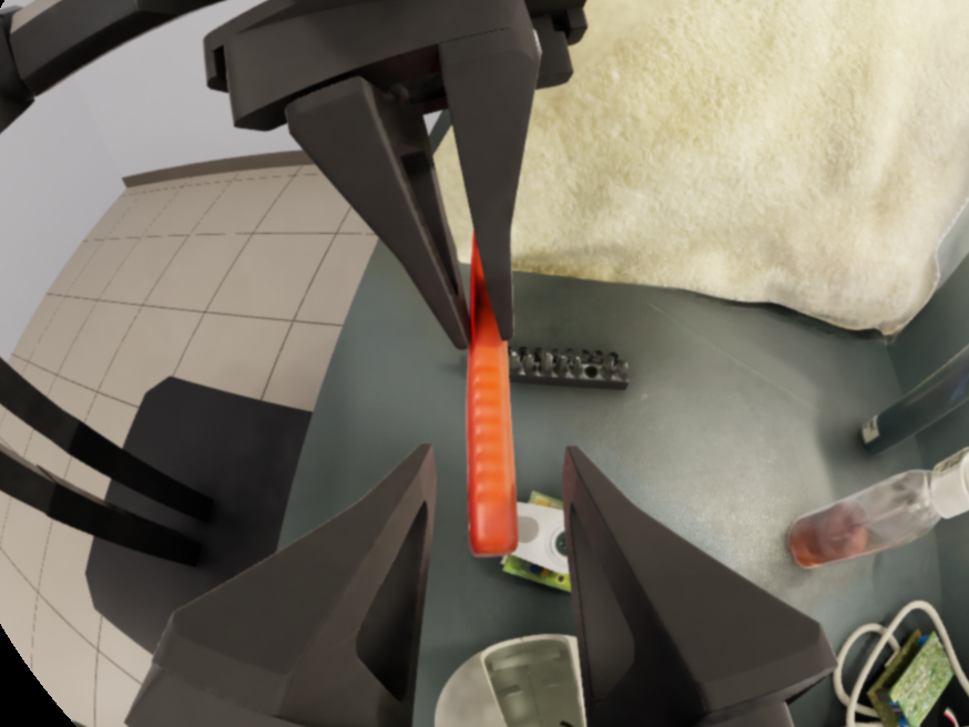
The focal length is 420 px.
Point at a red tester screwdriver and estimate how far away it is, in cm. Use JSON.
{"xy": [498, 509], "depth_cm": 9.2}
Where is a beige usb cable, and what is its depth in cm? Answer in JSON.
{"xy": [854, 636], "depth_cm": 12.6}
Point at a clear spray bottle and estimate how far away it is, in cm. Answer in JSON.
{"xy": [842, 530], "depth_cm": 13.0}
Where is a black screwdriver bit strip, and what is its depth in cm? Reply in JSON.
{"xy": [605, 370], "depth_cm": 22.1}
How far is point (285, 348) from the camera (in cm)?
109.4
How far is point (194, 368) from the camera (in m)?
1.029
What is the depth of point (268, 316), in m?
1.163
